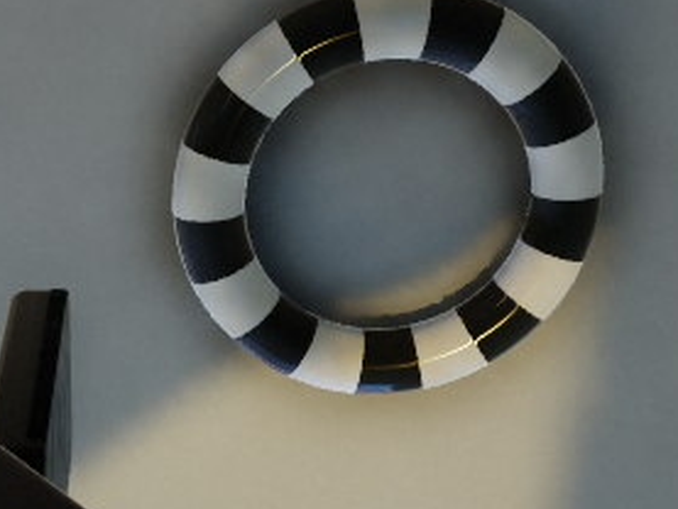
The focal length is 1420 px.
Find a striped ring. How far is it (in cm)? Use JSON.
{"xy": [502, 302], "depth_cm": 20.7}
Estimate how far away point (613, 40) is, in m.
0.198
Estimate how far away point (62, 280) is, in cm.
21.1
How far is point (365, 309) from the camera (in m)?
0.215
